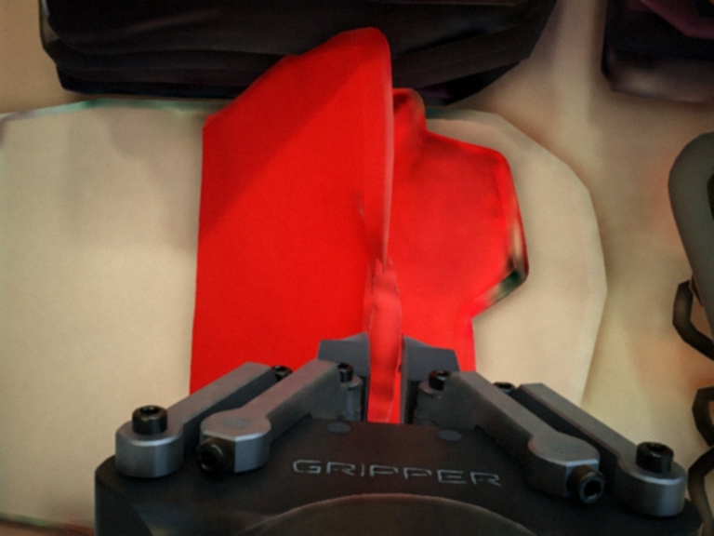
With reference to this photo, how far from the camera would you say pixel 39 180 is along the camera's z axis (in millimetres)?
364

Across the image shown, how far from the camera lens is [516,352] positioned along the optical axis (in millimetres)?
317

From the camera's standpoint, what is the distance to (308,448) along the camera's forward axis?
13.2 cm

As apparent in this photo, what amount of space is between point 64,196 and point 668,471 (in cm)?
30.9

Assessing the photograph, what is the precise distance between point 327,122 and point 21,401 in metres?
0.214

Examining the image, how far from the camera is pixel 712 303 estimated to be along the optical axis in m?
0.250

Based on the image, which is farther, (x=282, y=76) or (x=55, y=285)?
(x=55, y=285)

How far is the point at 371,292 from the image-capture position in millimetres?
241

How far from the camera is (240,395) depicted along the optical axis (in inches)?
5.57

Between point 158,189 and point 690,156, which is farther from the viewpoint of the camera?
point 158,189

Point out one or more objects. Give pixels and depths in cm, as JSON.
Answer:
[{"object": "dark hanger", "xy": [682, 307], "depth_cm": 28.9}]

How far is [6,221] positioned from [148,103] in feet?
0.288

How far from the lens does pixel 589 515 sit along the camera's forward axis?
0.117 m

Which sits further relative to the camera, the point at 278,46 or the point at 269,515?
the point at 278,46

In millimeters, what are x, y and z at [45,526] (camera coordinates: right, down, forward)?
(-143, 118, 362)

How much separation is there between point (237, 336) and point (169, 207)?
81 mm

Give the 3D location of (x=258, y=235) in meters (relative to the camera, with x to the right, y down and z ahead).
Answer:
(-0.036, -0.012, 0.288)

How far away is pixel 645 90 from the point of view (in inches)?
12.00
